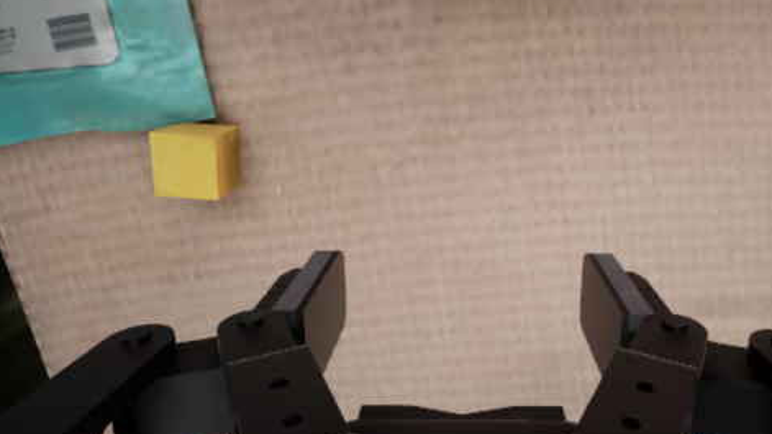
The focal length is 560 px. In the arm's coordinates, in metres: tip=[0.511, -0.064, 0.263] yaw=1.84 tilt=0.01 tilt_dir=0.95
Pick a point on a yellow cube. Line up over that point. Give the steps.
Yellow cube: at (217, 161)
Going straight down, the gripper lands at: (463, 148)
Error right in the picture: about -0.131 m
Error up in the picture: about -0.001 m
Picture right, in the arm's axes = (cos(yaw), sin(yaw)) = (cos(1.84), sin(1.84)) = (-0.266, 0.964)
Picture up, in the arm's axes = (-sin(yaw), cos(yaw)) = (-0.964, -0.266)
Move = error right * picture right + error up * picture up = -0.131 * (-0.266, 0.964) + (-0.001) * (-0.964, -0.266) = (0.036, -0.126) m
Target = tip + move = (0.511, -0.064) + (0.036, -0.126) = (0.547, -0.190) m
Length of the move = sqrt(0.036^2 + (-0.126)^2) = 0.131 m
Lined up before the move (within 0.02 m)? 0.131 >= 0.02, so no
